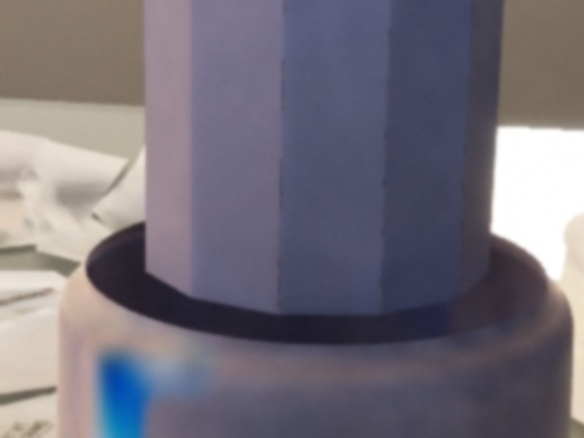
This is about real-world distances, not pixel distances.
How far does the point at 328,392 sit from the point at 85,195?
735mm

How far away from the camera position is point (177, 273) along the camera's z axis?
0.549 feet

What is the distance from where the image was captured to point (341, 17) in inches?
5.95

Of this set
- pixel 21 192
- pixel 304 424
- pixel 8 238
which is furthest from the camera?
pixel 21 192

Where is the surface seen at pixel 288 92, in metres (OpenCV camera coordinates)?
(0.000, -0.014, 0.153)

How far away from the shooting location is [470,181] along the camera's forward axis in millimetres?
166

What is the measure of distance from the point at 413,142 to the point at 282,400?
3.3 centimetres

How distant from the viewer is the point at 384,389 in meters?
0.152

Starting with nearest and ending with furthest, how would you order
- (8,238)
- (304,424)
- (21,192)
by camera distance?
(304,424), (8,238), (21,192)

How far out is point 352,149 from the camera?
0.155 m

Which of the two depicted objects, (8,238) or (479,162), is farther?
(8,238)

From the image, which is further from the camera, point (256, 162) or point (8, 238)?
point (8, 238)

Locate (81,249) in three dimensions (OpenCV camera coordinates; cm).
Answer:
(-11.6, 1.7, 75.0)

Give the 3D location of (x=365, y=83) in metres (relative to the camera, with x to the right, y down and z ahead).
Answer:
(0.008, -0.015, 0.153)

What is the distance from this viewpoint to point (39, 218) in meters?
0.814

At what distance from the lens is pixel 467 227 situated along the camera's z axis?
0.167 meters

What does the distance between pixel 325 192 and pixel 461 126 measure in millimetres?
18

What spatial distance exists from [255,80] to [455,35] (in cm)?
2.4

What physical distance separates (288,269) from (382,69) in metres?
0.026

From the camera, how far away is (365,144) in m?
0.155

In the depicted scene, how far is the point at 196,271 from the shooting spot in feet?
0.538

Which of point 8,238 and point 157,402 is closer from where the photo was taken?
point 157,402
